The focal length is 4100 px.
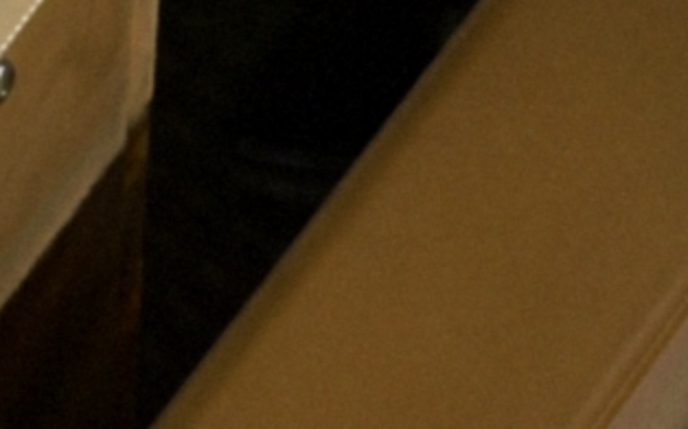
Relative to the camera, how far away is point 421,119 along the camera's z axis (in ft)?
3.970

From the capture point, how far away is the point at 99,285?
4.794ft

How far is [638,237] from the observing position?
3.931 ft

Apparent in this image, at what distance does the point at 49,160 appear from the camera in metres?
1.289

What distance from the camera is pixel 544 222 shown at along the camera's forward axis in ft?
3.929

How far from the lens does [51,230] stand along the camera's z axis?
1346 mm

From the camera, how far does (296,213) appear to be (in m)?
1.950

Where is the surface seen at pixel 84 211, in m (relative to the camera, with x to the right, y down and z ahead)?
(-0.087, -0.001, 1.373)

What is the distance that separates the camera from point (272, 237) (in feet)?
6.381

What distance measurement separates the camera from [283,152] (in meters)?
1.952

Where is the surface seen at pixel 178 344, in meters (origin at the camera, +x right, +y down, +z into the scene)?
(-0.078, 0.061, 1.921)
